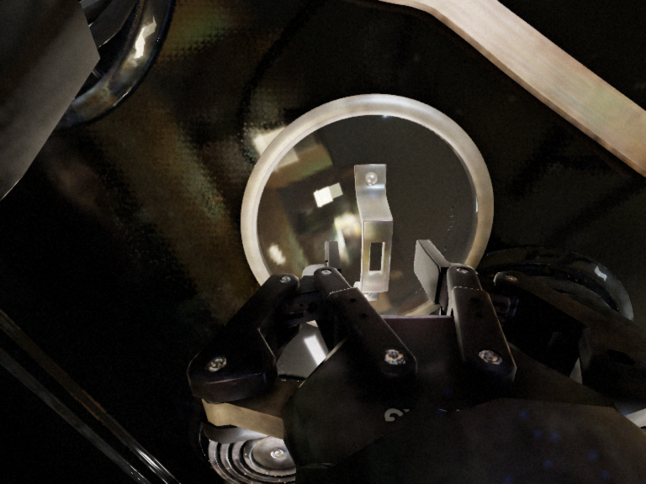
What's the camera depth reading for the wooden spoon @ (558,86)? Maybe 16.2 cm.
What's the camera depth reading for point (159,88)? Maybe 16.7 cm.
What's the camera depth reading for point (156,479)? Maybe 30.7 cm.
